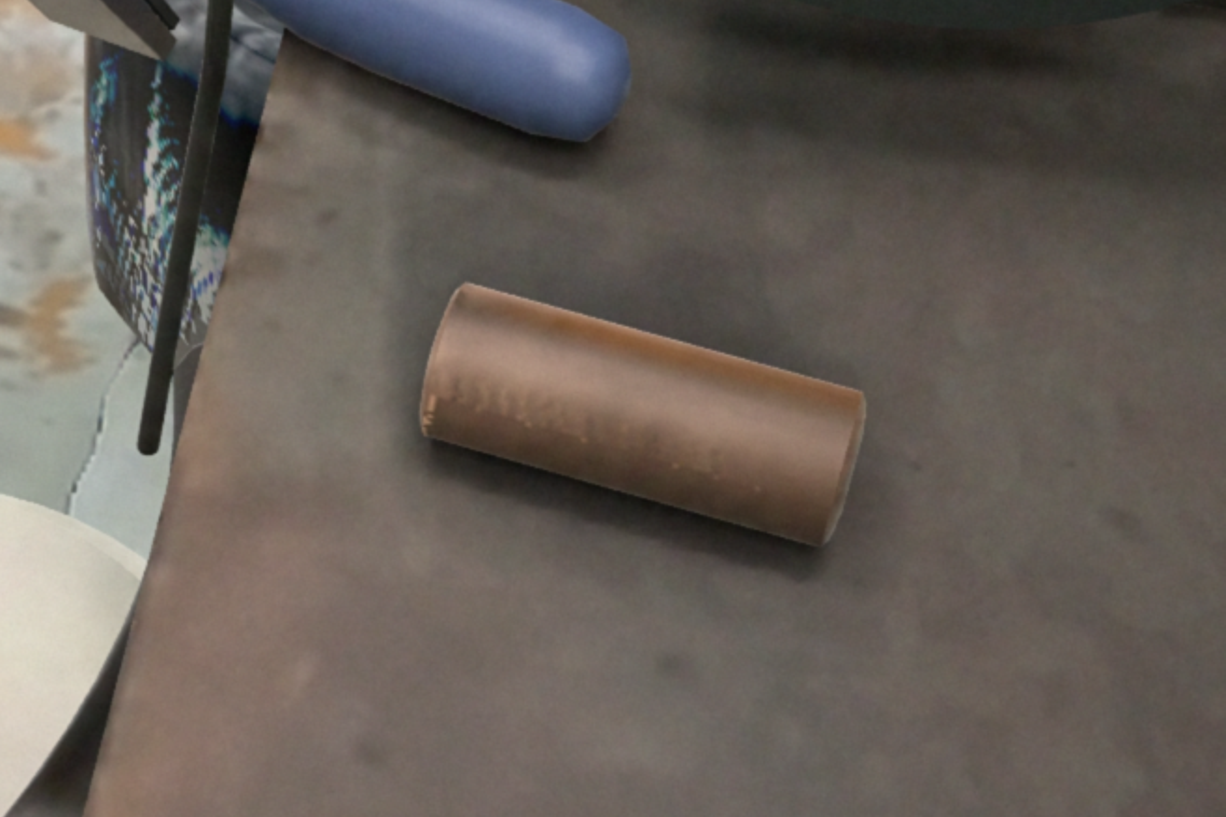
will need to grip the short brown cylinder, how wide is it 22 millimetres
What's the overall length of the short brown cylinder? 60 millimetres
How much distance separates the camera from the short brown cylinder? 498 millimetres
